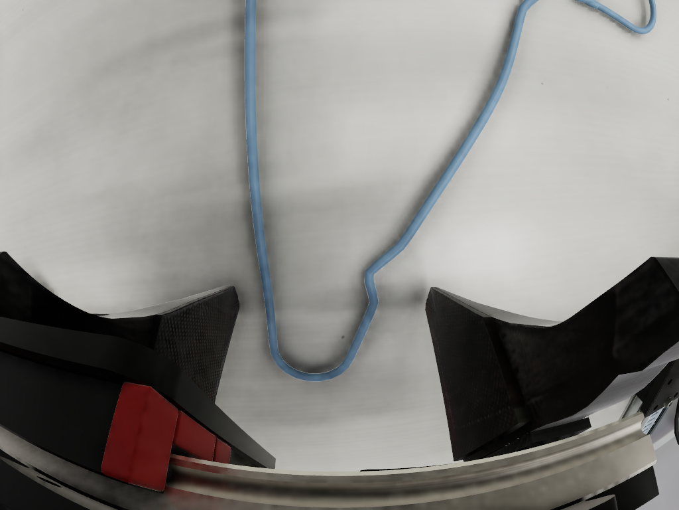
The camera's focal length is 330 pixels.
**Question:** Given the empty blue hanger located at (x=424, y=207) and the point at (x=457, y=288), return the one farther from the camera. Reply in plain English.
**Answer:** The point at (x=457, y=288) is farther.

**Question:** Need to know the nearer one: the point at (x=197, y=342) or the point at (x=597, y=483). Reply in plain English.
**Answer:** Looks like the point at (x=597, y=483).

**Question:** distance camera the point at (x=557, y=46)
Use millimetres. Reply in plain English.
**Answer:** 107mm.

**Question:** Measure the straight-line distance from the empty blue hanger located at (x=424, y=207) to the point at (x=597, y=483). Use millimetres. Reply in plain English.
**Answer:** Approximately 117mm.

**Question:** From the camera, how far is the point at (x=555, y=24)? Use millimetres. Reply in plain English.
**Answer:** 103mm.

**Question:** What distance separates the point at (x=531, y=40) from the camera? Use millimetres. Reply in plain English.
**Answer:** Roughly 107mm from the viewpoint.

